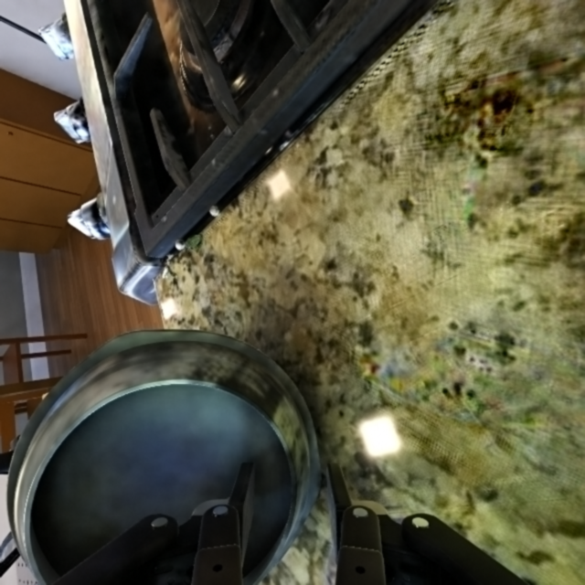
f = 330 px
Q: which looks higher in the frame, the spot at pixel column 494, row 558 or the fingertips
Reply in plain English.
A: In the frame, the fingertips appear higher than the spot at pixel column 494, row 558.
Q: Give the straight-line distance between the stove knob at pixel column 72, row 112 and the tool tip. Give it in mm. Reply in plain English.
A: Approximately 439 millimetres.
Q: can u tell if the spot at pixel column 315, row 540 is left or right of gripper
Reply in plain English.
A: Right, that's it.
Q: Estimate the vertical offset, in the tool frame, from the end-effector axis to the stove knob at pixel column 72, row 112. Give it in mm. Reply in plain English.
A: The up/down move of the end effector in its own frame that lines it up with the stove knob at pixel column 72, row 112 is 302 millimetres up.
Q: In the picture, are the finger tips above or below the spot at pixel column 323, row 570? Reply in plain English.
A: The finger tips appear above the spot at pixel column 323, row 570 in the picture.
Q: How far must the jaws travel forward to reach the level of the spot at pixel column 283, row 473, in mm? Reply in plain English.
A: 5 millimetres forward.
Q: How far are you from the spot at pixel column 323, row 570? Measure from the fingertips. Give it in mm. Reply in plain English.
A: Approximately 63 millimetres.
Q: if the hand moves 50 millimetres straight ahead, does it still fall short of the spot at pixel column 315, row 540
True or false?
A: false
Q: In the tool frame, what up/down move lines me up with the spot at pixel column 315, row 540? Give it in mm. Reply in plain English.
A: The up/down move of the end effector in its own frame that lines it up with the spot at pixel column 315, row 540 is 43 millimetres down.
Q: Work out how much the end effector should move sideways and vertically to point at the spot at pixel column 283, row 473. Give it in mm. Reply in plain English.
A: Slide 3 millimetres to the left and 3 millimetres up.
